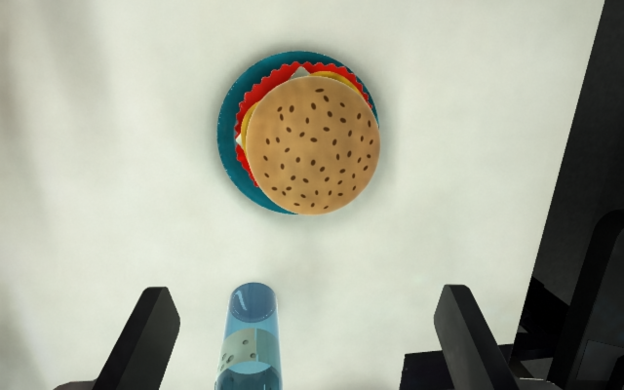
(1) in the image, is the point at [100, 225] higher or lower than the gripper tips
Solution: higher
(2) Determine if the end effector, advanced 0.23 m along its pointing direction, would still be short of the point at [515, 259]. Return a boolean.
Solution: false
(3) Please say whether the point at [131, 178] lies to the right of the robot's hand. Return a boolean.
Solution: false
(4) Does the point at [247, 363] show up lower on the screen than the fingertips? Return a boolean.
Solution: true
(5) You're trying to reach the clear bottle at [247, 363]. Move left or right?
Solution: left
